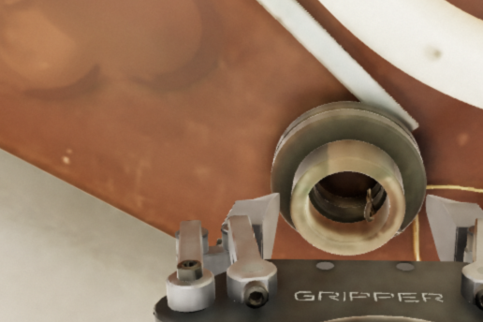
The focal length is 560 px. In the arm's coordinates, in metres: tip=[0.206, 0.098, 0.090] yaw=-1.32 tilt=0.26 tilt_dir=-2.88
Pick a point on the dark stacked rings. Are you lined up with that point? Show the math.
Dark stacked rings: at (337, 117)
Spot straight below the gripper: (350, 160)
Offset right in the picture ≈ -0.007 m
Offset up in the picture ≈ 0.030 m
Picture right, in the arm's axes = (cos(yaw), sin(yaw)) = (cos(-1.32), sin(-1.32)) = (0.248, -0.969)
Picture up, in the arm's axes = (-sin(yaw), cos(yaw)) = (0.969, 0.248)
Move = offset right × picture right + offset up × picture up = -0.007 × (0.248, -0.969) + 0.030 × (0.969, 0.248) = (0.027, 0.014) m
Target = tip + move = (0.206, 0.098) + (0.027, 0.014) = (0.233, 0.112) m
Distance to move = √(0.027² + 0.014²) = 0.030 m
Lined up (within 0.02 m)? 0.030 ≥ 0.02, so no
